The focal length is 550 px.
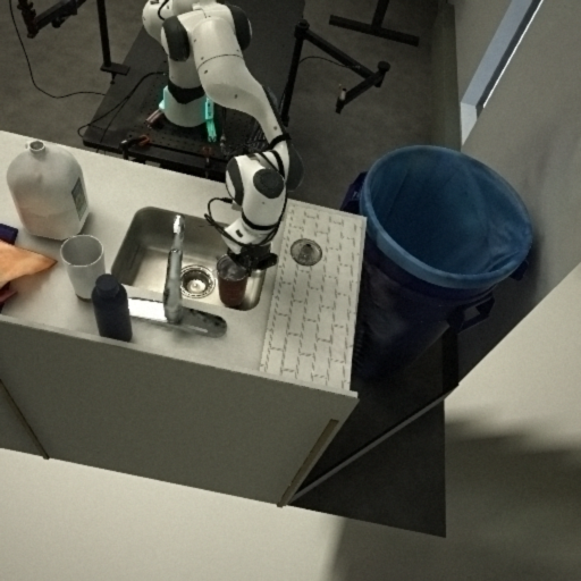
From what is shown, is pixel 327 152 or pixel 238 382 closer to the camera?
pixel 238 382

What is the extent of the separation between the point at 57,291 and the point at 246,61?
4.294ft

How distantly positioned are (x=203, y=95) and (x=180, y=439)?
1092 mm

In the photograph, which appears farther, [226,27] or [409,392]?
[409,392]

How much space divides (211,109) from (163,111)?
0.533 ft

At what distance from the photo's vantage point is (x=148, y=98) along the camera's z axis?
1.931 metres

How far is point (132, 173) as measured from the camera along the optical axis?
1564mm

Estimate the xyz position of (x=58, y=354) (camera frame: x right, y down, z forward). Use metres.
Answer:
(-0.517, 0.143, 1.219)

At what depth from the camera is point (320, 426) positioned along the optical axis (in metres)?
1.321

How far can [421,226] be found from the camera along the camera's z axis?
2.181 metres

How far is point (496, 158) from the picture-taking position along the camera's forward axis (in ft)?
7.726

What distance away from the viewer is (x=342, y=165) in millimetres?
3039

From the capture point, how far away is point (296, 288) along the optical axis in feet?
4.687

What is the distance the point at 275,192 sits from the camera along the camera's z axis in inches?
45.26

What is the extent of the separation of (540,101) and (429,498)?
5.089 ft

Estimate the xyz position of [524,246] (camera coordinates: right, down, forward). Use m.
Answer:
(0.738, -0.138, 1.722)

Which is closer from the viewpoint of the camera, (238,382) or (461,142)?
(238,382)
